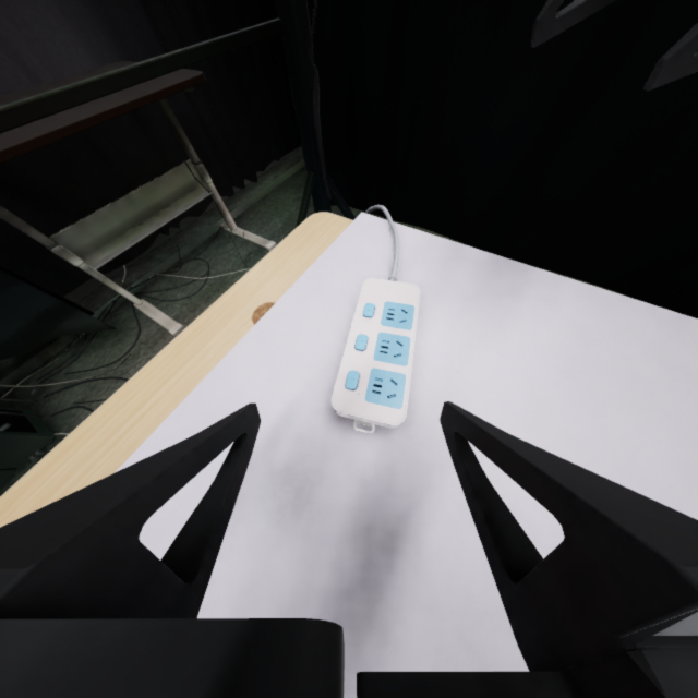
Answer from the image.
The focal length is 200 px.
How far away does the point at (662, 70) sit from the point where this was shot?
Roughly 11.7cm
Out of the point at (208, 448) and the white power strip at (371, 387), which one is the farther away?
The white power strip at (371, 387)
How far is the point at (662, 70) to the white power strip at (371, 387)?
Roughly 26.4cm
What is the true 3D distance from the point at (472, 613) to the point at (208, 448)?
Roughly 21.8cm
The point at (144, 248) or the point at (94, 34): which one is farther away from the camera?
The point at (144, 248)
